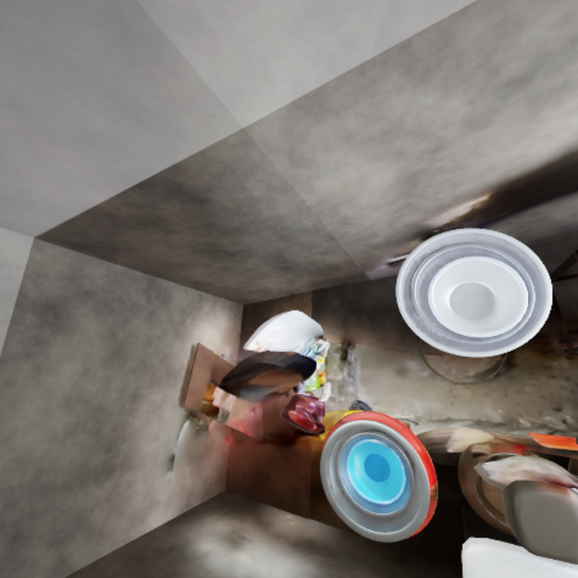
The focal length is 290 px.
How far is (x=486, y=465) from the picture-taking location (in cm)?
129.5

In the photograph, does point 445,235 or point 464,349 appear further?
point 445,235

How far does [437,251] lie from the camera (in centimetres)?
149.4

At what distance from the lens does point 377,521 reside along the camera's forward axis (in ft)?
4.642

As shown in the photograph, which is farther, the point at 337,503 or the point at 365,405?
the point at 365,405

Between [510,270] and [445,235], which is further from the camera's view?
[445,235]

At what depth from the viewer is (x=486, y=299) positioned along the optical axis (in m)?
1.460

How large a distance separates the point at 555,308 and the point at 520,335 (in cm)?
89.4

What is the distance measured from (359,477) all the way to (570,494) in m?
0.830

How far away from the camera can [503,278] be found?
1.384 meters

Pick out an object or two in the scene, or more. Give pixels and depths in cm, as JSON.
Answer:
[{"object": "grey basin", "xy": [411, 523], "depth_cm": 129.2}, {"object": "maroon bag", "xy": [301, 409], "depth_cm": 211.8}, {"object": "blue basin", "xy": [370, 467], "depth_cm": 155.6}]

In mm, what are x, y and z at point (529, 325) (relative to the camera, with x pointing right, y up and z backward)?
(1026, -156, -1274)

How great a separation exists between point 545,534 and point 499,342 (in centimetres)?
70.4

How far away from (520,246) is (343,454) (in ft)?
4.309

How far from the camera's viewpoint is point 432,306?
1.431 m

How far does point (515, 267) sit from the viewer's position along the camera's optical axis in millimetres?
1335

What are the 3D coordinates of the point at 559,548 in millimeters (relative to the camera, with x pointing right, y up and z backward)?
(977, -937, -1089)

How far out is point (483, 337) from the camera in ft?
4.358
